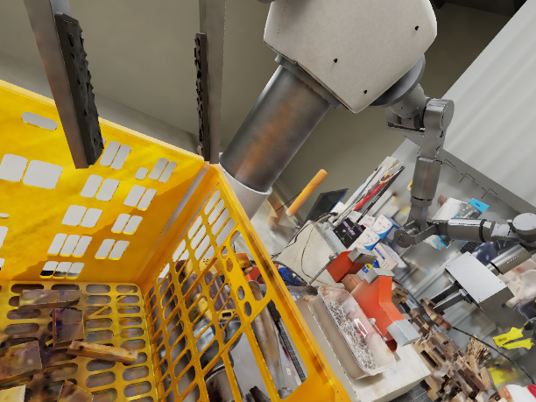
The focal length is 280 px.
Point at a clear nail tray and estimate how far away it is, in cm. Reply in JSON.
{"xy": [347, 342], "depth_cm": 45.2}
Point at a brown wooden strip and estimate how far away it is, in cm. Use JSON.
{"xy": [66, 299], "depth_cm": 34.0}
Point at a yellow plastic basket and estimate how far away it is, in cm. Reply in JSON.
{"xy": [162, 233], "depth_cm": 39.1}
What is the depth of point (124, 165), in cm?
30.9
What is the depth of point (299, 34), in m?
0.470
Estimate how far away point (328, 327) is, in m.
0.493
